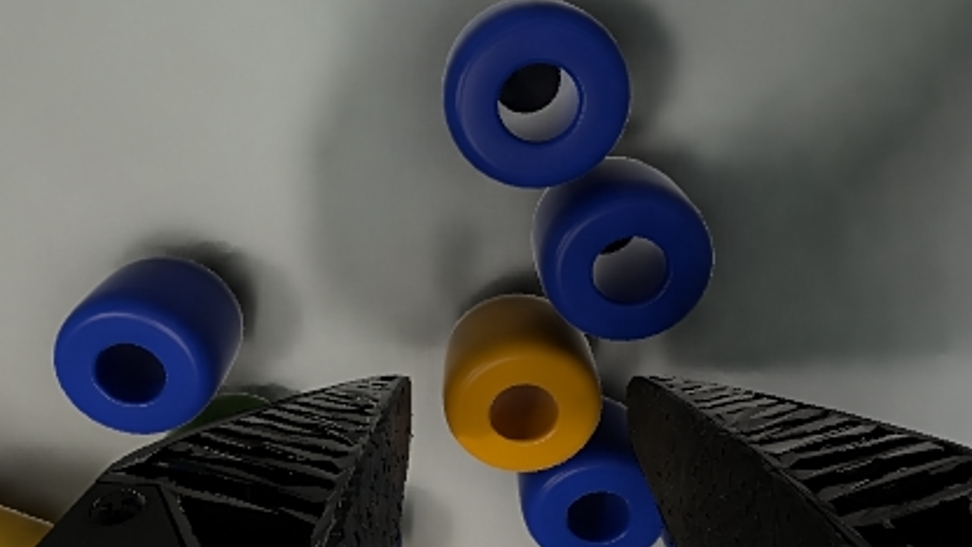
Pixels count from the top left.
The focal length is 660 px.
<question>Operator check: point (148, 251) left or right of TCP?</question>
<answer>Left</answer>
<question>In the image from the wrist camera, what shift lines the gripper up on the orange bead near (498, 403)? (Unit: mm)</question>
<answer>3 millimeters left / 3 millimeters down</answer>
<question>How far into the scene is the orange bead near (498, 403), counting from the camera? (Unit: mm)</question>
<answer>121 millimeters</answer>
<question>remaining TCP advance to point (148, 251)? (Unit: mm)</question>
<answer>10 millimeters</answer>
